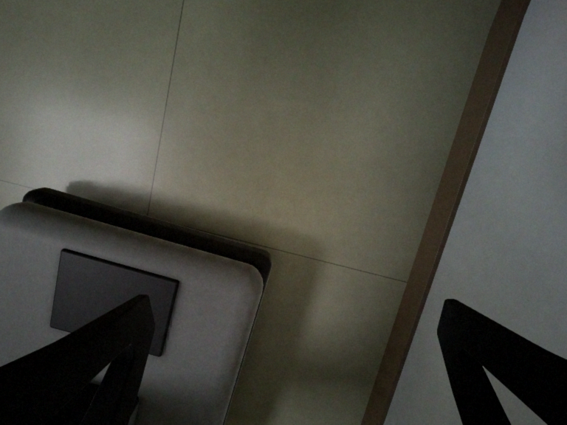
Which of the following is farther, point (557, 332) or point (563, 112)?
point (563, 112)

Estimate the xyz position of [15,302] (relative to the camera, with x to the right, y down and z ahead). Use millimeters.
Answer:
(-460, 154, 632)

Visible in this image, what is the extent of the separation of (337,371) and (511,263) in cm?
50.9

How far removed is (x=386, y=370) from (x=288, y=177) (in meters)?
0.47

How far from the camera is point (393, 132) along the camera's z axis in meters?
0.73

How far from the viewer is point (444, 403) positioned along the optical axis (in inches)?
22.42

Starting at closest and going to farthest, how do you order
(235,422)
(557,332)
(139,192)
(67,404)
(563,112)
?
(557,332) < (563,112) < (67,404) < (139,192) < (235,422)

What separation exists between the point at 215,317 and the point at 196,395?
0.16 meters

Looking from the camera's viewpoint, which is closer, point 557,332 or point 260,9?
point 557,332

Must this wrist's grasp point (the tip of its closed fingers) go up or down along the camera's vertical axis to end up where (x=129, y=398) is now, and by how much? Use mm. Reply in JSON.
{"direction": "down", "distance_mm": 20}

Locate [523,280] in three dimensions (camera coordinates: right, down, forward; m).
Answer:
(0.299, 0.084, 0.458)

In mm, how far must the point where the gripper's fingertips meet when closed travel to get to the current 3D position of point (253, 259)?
587

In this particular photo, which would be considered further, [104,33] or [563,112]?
[104,33]

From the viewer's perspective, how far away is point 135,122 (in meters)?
0.74

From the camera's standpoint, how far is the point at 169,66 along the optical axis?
0.71 metres

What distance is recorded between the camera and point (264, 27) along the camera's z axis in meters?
0.69

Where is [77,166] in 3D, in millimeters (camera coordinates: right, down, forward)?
(-429, -96, 764)

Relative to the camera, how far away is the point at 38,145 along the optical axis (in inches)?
29.80

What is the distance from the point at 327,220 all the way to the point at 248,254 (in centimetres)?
18.7

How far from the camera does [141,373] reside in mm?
107

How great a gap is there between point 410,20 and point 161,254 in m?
0.61

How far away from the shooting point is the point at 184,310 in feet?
2.05

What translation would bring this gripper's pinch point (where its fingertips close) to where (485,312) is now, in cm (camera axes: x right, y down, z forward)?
(28.2, 11.0, 40.5)

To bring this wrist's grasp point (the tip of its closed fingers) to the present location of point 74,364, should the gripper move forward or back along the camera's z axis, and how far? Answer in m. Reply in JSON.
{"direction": "back", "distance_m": 0.039}

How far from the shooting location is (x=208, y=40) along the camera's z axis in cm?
69.9

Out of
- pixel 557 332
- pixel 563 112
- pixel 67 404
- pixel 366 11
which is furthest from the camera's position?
pixel 366 11

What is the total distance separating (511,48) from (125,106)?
0.70 metres
